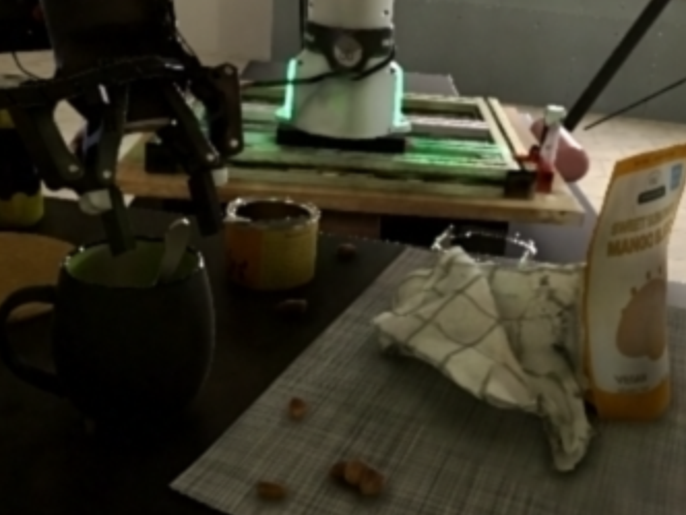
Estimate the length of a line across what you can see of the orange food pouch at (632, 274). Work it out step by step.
Actual span ≈ 19.2 cm
Edge pixels: (617, 419), (645, 151)
Span in pixels = √((645 - 617)² + (419 - 151)²) = 269 px
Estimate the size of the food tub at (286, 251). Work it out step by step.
Actual span ≈ 8.2 cm
Edge pixels: (225, 244), (316, 244)
Span in pixels = 316 - 225 = 91 px
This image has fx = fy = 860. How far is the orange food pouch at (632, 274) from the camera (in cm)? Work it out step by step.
Distance from the camera = focal length · actual span / span in pixels = 860 · 19.2 / 269 = 61.4 cm
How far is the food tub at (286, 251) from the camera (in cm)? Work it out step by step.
Distance from the camera = focal length · actual span / span in pixels = 860 · 8.2 / 91 = 77.5 cm
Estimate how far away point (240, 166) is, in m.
1.125
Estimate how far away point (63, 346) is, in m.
0.531
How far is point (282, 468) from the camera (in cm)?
53.8
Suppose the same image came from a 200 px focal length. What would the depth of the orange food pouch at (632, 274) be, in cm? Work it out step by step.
Distance from the camera = focal length · actual span / span in pixels = 200 · 19.2 / 269 = 14.3 cm
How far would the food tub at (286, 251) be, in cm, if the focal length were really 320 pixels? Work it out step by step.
Distance from the camera = focal length · actual span / span in pixels = 320 · 8.2 / 91 = 28.8 cm
